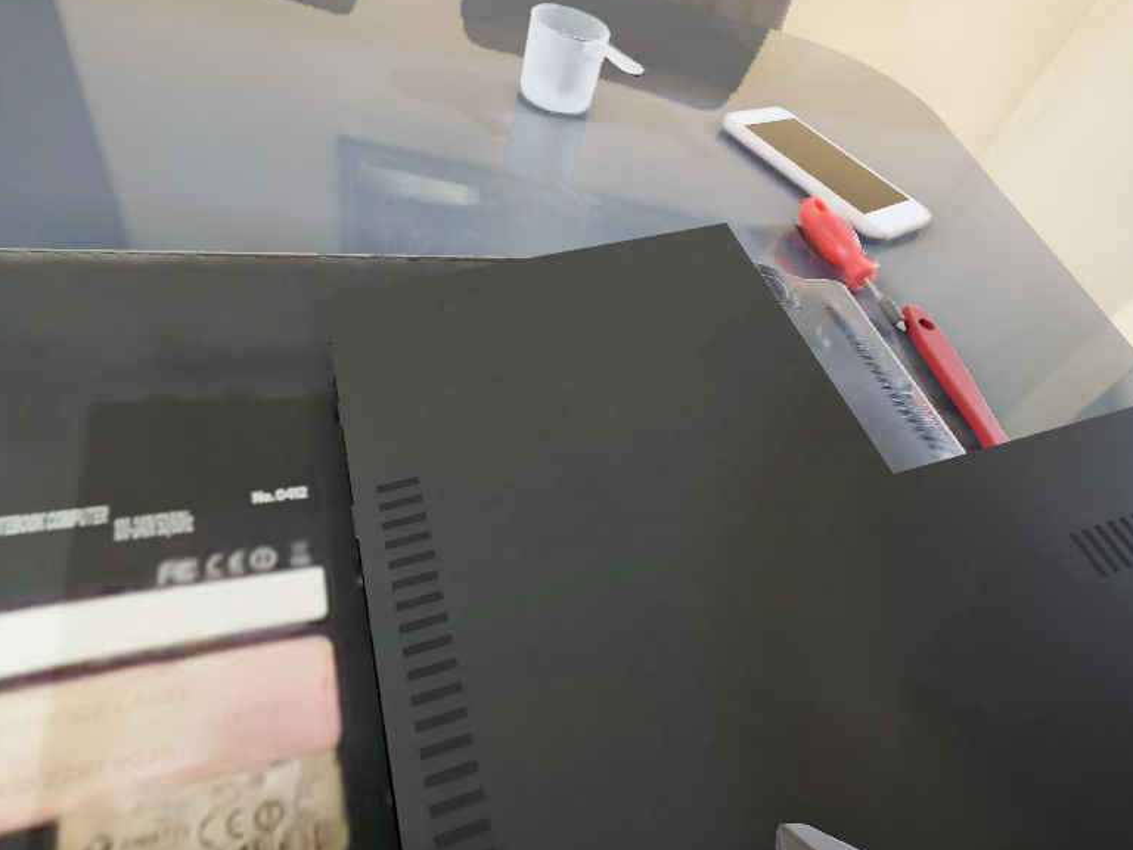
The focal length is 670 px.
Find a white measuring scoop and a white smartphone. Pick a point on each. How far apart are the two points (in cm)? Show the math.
White measuring scoop: pixel (548, 68), depth ≈ 39.8 cm
White smartphone: pixel (874, 198), depth ≈ 43.7 cm
Offset in the image plane ≈ 22.1 cm
Depth offset = 43.7 − 39.8 = 3.9 cm
Straight-line distance = √(offset in the image plane² + depth offset²) = √(22.1² + 3.9²) = 22.4 cm
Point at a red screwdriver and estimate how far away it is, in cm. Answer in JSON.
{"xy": [812, 220], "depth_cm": 38.0}
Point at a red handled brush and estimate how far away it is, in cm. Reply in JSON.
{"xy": [927, 340], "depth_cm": 34.7}
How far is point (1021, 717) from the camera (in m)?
0.114
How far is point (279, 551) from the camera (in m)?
0.153
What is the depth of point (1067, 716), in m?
0.114
